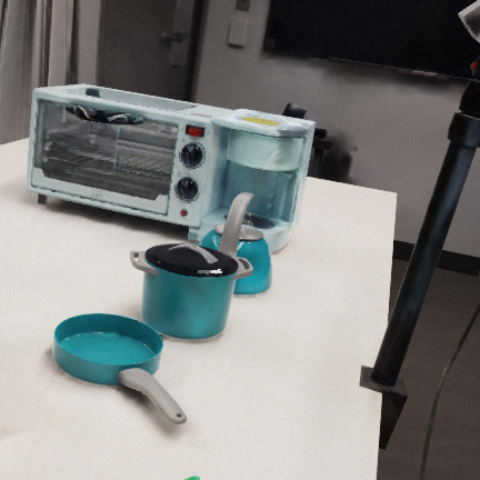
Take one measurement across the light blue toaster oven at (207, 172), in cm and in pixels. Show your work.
Actual span ≈ 46.7 cm
Endpoints: (29, 145), (304, 188)
Apparent span = √((304 - 29)² + (188 - 145)²) = 278 px
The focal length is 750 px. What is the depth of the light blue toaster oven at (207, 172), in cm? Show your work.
Distance = focal length · actual span / apparent span = 750 · 46.7 / 278 = 126.0 cm
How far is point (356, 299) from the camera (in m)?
1.078
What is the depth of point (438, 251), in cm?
76.7
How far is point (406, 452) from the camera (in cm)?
214.1
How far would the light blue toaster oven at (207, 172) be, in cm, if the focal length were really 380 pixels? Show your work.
Distance = focal length · actual span / apparent span = 380 · 46.7 / 278 = 63.8 cm
